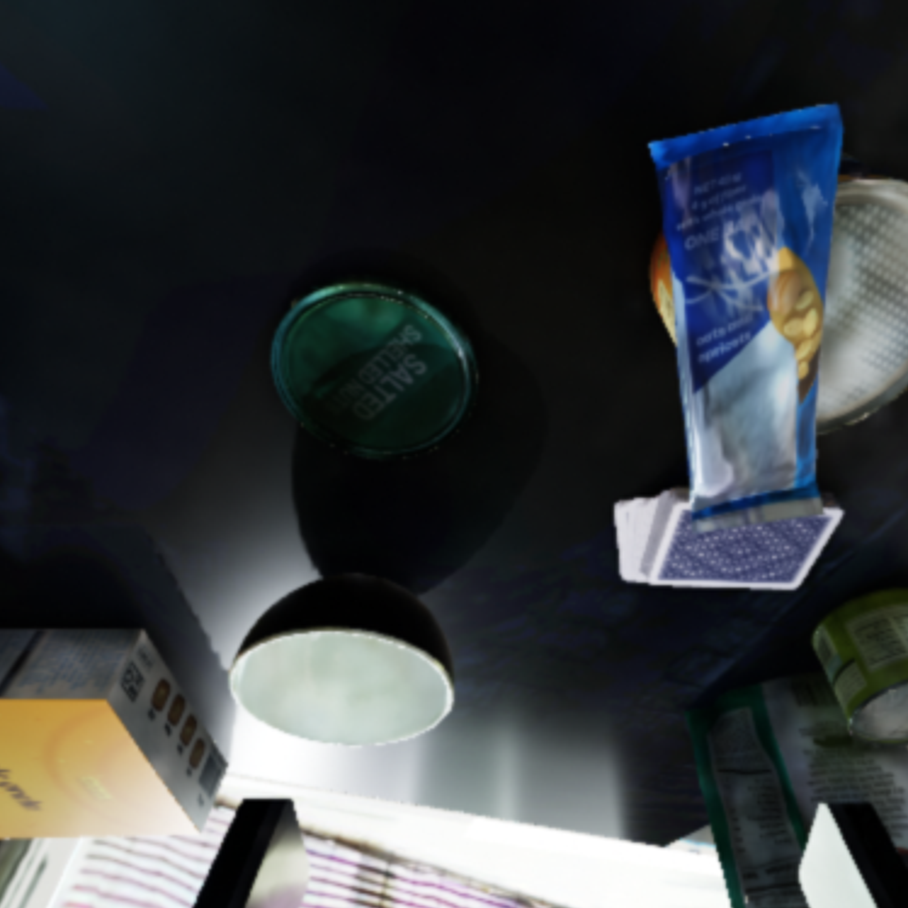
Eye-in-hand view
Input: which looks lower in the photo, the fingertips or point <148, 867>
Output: point <148, 867>
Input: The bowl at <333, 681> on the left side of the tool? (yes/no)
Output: yes
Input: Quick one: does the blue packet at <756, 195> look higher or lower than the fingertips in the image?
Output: higher
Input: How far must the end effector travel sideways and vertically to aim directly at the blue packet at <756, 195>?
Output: 2.1 inches to the right, 3.8 inches up
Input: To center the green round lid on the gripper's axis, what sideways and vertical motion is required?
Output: 2.6 inches to the left, 0.9 inches up
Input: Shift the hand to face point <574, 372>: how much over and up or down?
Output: 0.6 inches to the right, 1.0 inches up
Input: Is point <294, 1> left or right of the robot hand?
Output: left
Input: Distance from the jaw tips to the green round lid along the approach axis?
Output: approx. 6.8 inches
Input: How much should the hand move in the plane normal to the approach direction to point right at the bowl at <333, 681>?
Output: 4.8 inches to the left, 6.6 inches down
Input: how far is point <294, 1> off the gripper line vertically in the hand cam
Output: 5.8 inches up
